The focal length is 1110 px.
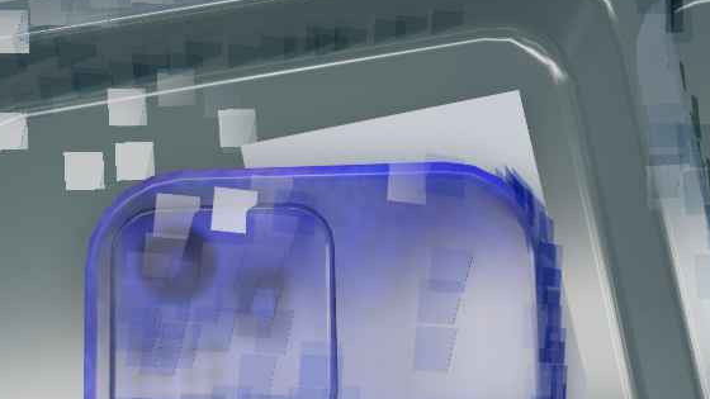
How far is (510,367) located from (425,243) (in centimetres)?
1.6

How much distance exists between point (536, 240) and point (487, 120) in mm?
23

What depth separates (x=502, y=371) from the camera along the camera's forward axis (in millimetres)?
120

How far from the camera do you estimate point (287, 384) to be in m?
0.12

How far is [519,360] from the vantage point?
120mm

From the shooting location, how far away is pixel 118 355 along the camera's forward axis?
0.398ft

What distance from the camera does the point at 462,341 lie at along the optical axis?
0.12 metres

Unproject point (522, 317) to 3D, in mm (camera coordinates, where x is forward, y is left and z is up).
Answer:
(121, -18, -13)

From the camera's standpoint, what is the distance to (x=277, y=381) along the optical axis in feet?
0.40

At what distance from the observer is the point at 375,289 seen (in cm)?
12.2

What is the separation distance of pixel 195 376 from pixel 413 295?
2.5cm

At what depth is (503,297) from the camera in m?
0.12

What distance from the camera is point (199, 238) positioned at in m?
0.12

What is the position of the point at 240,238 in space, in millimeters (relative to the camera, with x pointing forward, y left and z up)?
(123, 13, -4)

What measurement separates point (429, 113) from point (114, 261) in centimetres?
4.4

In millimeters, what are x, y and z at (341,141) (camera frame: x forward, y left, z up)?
(140, 2, 7)

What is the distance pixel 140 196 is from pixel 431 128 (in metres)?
0.04

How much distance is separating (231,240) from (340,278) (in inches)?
0.50
